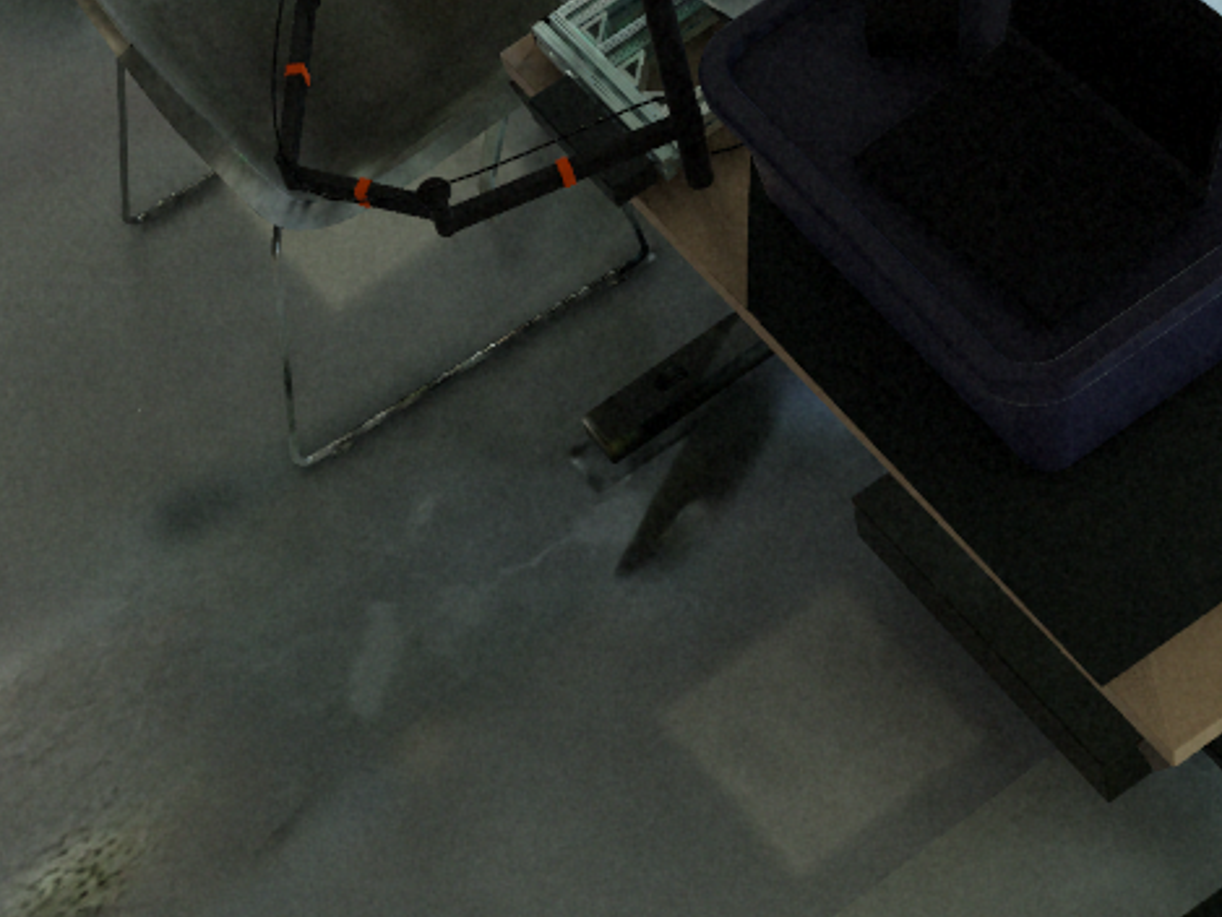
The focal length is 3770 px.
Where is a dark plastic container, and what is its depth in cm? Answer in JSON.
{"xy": [790, 92], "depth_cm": 398.0}
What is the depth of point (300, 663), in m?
4.889
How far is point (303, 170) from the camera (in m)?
4.146
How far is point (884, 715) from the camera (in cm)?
467.9
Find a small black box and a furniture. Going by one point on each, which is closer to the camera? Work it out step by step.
Small black box: pixel (908, 27), depth ≈ 394.0 cm
Furniture: pixel (186, 56), depth ≈ 482.3 cm
Depths: 394.0 < 482.3
Answer: small black box
